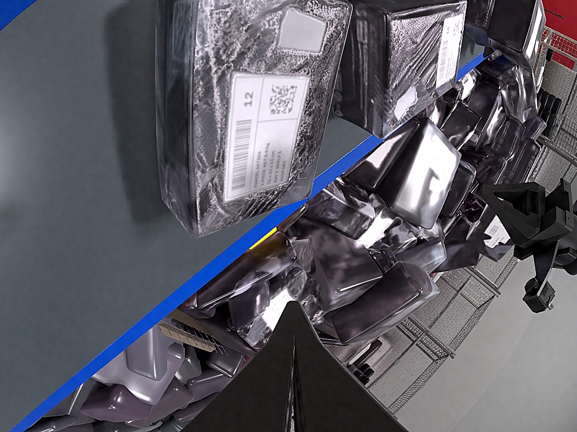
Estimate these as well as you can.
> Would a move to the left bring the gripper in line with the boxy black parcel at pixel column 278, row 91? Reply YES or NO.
YES
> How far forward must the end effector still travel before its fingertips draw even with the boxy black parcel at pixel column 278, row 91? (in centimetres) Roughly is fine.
23
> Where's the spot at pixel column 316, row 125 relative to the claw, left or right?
right
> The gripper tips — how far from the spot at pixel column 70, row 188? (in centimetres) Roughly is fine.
33
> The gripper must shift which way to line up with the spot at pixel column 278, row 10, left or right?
left
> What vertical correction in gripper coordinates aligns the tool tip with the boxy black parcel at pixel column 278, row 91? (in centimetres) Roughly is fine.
up by 8
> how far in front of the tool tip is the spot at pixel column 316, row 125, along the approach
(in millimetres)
288
